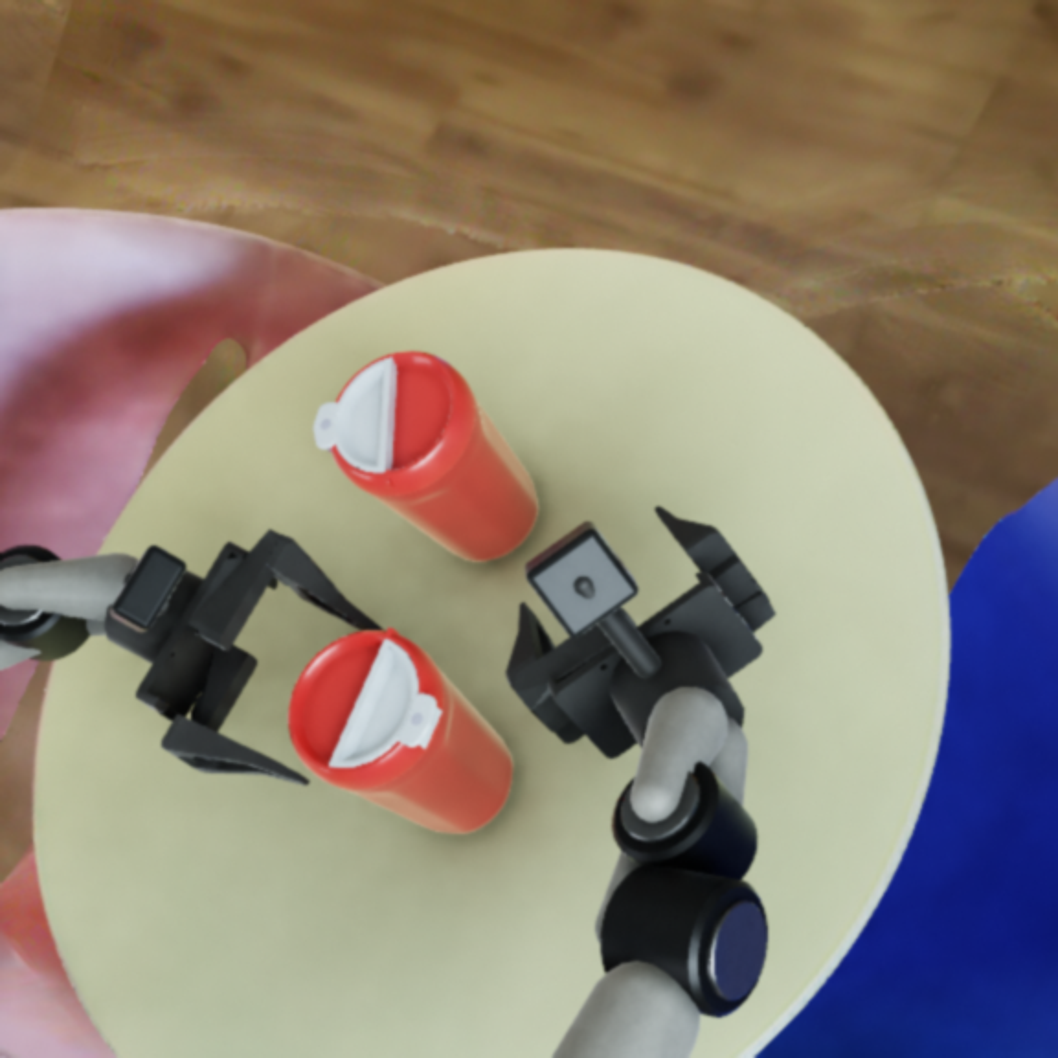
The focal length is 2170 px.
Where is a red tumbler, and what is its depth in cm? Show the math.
Pixel: (496, 515)
Endpoints: (427, 534), (512, 452)
Size in the image = √((512 − 427)² + (534 − 452)²) = 118 px
Actual size ≈ 7.1 cm
Distance from the camera = focal length × actual size ÷ size in the image = 2170 × 7.1 ÷ 118 = 130.6 cm
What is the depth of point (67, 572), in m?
1.229
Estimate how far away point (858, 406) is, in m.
1.290
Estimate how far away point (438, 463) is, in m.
1.208
